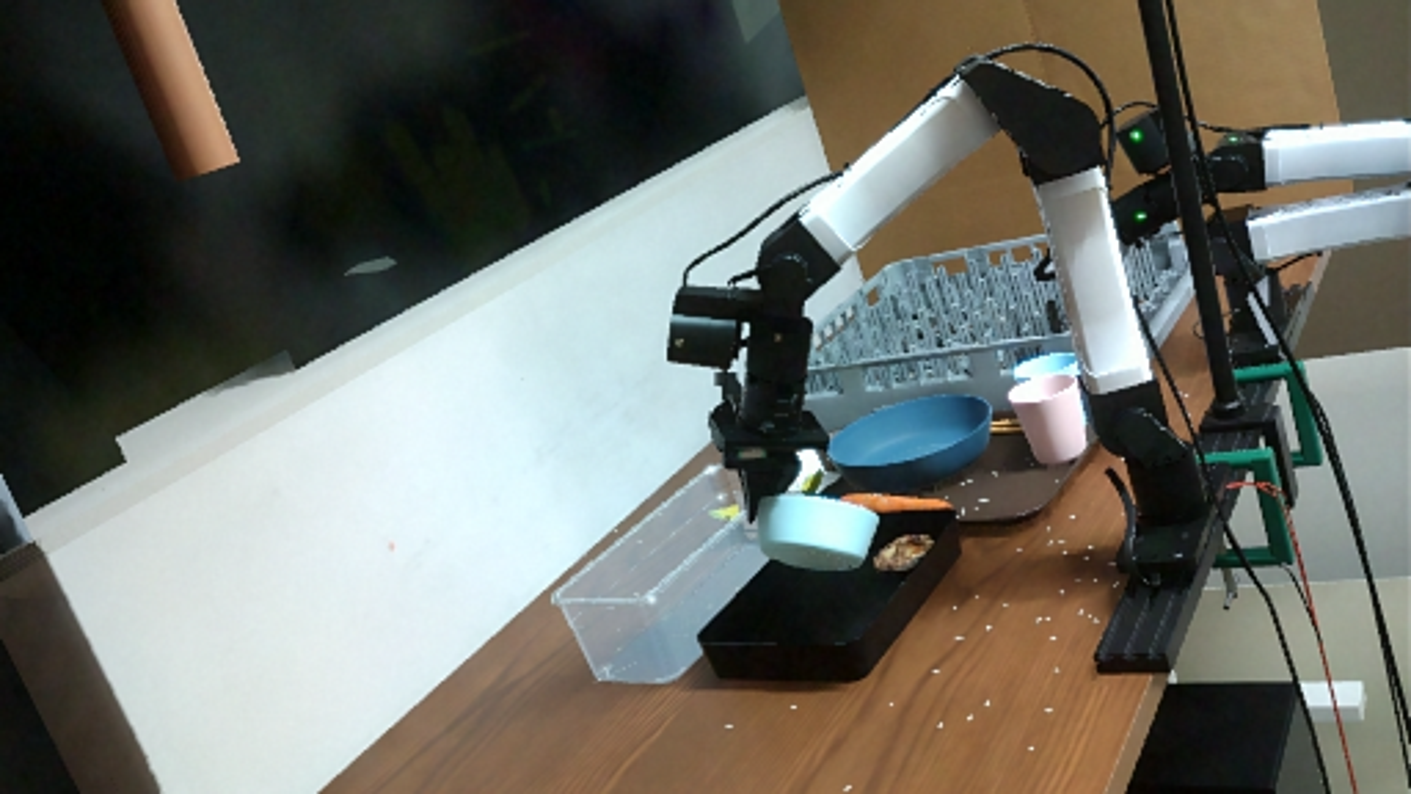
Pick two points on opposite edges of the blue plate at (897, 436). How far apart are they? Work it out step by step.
Actual size ~ 18.9 cm
Edges: (832, 465), (991, 425)
Apparent size = sqrt((991 - 832)**2 + (465 - 425)**2) = 164 px
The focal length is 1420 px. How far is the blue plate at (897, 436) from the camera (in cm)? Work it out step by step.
Distance = focal length * actual size / apparent size = 1420 * 18.9 / 164 = 163.6 cm
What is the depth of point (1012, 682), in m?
1.200
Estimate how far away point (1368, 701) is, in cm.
226.6
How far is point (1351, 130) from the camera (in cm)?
156.4
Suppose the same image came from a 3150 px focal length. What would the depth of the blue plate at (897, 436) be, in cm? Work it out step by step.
Distance = focal length * actual size / apparent size = 3150 * 18.9 / 164 = 363.0 cm
